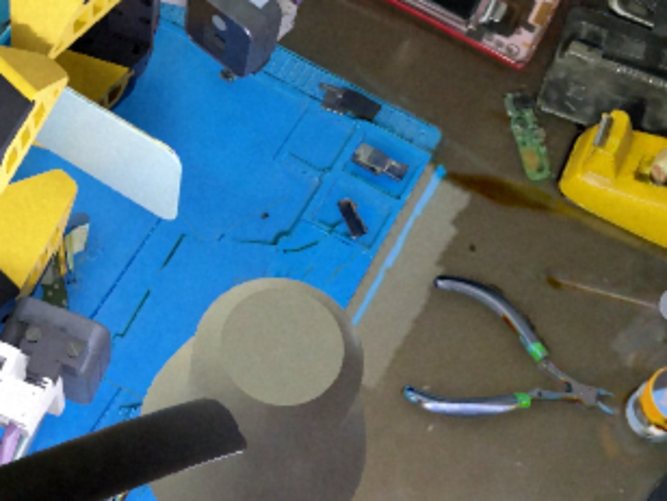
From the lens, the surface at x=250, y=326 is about 23 centimetres away.
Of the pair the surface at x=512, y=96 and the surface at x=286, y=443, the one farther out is the surface at x=512, y=96.
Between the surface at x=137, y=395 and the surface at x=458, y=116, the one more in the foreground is the surface at x=137, y=395.
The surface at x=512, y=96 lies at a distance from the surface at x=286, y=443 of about 59 centimetres.
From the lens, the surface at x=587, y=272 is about 75 centimetres away.
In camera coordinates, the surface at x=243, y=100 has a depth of 76 centimetres.
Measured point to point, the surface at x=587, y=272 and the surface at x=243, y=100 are 24 centimetres apart.
